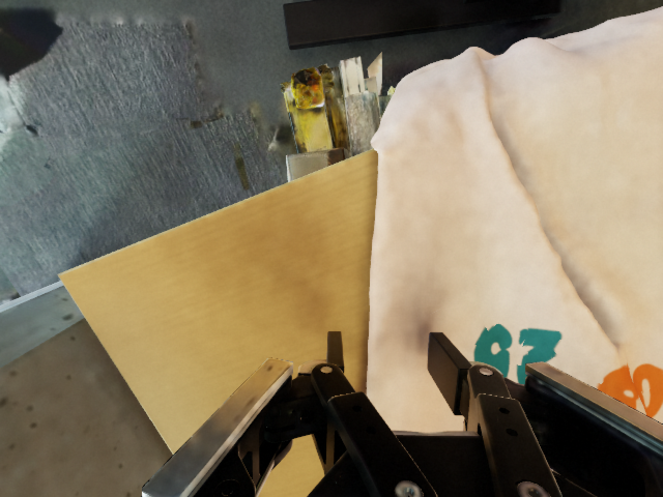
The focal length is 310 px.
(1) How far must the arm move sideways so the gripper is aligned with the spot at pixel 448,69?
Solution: Right by 34mm
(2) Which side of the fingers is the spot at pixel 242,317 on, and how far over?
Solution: Left by 81mm
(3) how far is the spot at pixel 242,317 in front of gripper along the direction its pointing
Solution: 19mm
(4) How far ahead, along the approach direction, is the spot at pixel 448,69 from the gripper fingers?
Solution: 17mm
